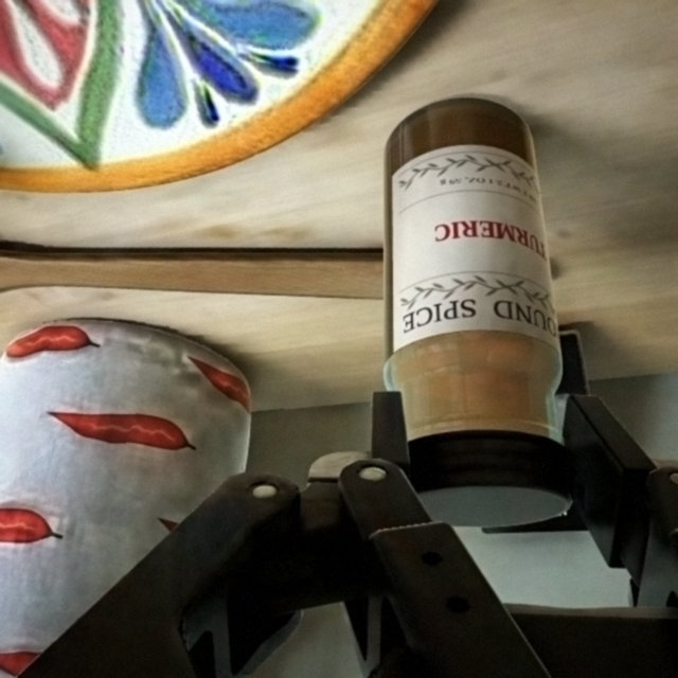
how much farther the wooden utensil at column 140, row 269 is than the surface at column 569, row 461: 11 cm
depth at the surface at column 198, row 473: 32 cm
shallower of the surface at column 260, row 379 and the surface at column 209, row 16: the surface at column 209, row 16
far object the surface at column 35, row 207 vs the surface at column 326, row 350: the surface at column 326, row 350
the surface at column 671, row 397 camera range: 35 cm
